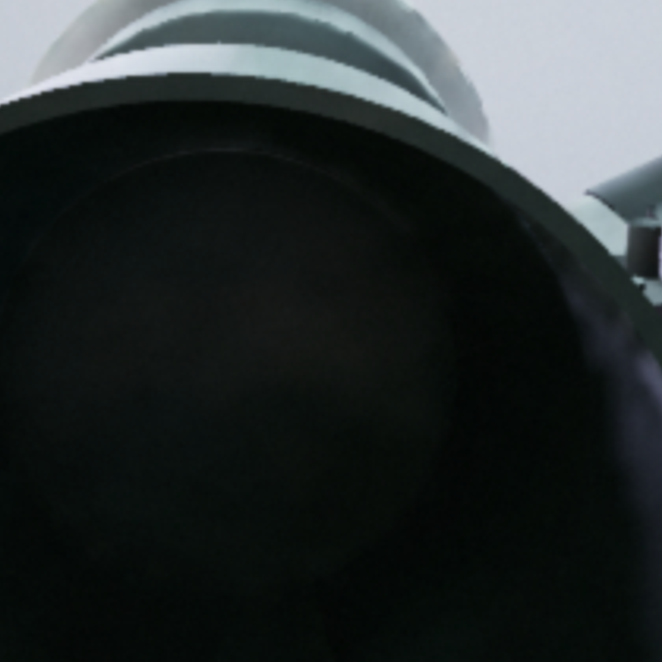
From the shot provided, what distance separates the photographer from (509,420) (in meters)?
0.191

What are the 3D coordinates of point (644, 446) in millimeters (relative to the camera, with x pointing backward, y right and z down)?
(-155, 25, 9)

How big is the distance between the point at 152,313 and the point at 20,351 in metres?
0.014

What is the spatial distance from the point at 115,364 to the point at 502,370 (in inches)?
1.57

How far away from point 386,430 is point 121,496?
28 millimetres

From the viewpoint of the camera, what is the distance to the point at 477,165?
12.7cm

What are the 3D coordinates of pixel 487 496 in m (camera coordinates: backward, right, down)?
(-0.194, 0.016, 0.017)

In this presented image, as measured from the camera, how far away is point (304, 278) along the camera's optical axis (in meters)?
0.197

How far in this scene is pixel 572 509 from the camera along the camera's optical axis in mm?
182

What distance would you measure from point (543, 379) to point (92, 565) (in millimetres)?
52

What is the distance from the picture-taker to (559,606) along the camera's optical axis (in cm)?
17.8

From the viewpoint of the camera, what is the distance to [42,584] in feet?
0.645

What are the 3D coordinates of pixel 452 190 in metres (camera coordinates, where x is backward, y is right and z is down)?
(-0.181, 0.011, -0.013)

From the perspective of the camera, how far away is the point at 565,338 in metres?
0.180

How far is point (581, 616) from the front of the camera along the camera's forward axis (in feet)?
0.562

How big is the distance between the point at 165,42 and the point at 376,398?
3.87 inches

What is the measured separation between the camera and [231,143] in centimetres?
19.2
